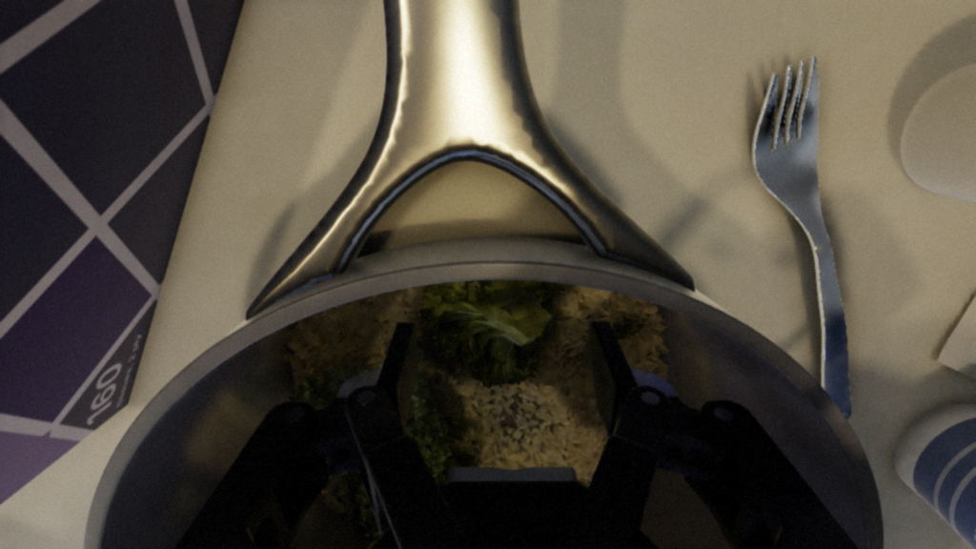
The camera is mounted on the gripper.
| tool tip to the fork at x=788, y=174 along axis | 5.0 cm |
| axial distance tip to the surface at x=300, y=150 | 4.8 cm |
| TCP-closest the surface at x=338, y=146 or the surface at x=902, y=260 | The surface at x=338, y=146 |
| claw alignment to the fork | Right 13.0 cm, up 5.1 cm |
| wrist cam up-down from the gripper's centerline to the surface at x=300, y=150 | Up 6.2 cm |
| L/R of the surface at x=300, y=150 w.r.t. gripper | Left |
